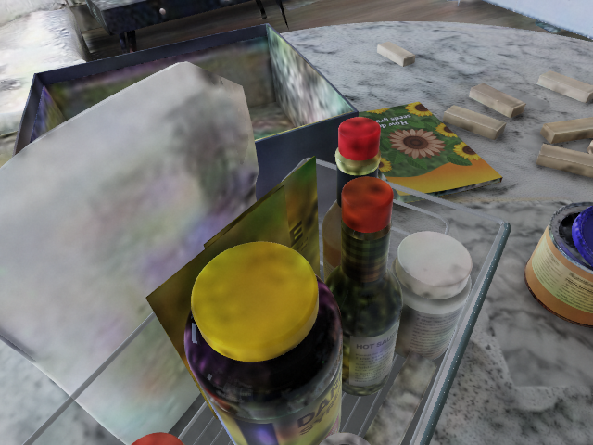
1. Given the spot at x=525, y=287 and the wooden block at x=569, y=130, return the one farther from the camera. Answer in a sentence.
That's the wooden block at x=569, y=130.
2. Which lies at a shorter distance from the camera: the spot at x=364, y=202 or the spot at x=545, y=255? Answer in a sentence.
It looks like the spot at x=364, y=202 is nearer.
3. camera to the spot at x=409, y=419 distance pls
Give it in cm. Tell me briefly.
26 cm from the camera.
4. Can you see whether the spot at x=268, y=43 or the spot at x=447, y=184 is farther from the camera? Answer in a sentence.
The spot at x=268, y=43 is more distant.
